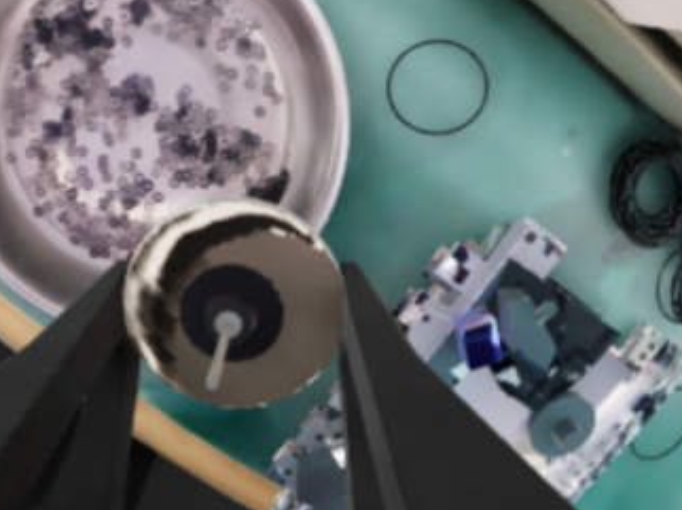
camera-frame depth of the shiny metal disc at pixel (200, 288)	4 in.
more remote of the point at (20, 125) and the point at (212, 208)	The point at (20, 125).
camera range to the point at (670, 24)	3 in.
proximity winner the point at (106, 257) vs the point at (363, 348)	The point at (363, 348).
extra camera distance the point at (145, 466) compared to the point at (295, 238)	24 in.
